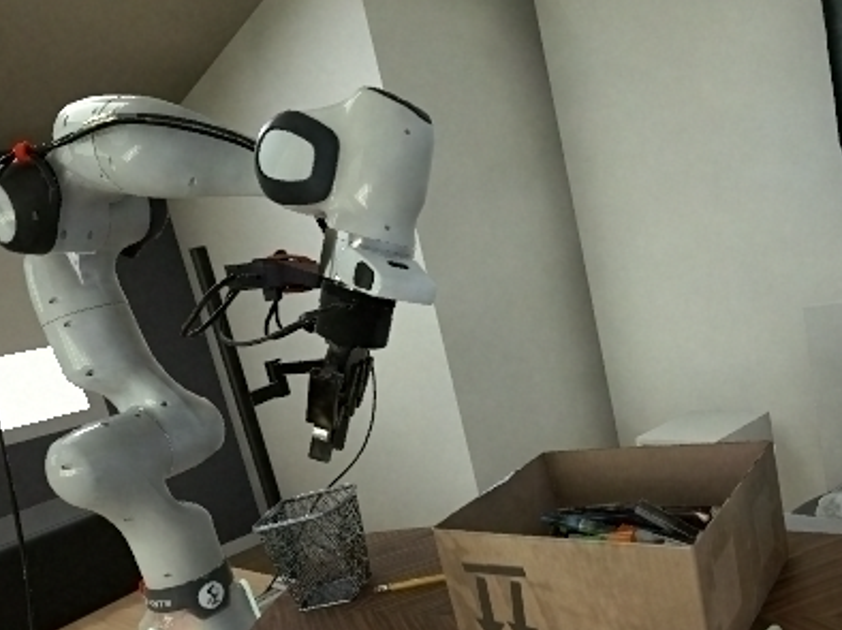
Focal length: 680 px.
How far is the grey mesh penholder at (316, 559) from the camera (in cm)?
79.2
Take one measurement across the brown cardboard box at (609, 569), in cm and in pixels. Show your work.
Actual size ≈ 28.6 cm
Edges: (444, 578), (786, 560)
Size in the image = √((786 − 444)² + (578 − 560)²) = 342 px
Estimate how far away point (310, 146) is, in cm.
62.4
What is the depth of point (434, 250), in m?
2.261
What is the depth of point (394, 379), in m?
2.589
